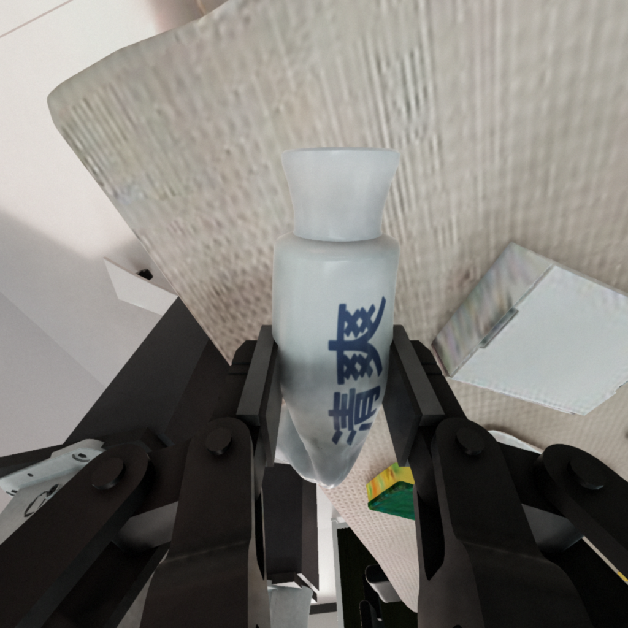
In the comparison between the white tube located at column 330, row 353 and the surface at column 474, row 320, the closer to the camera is the white tube located at column 330, row 353.
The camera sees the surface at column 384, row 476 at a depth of 334 mm.
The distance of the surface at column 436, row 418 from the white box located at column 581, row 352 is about 197 mm.
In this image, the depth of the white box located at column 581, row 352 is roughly 187 mm.
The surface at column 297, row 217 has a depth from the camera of 70 mm.
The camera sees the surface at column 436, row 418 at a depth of 62 mm.
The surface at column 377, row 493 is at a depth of 334 mm.
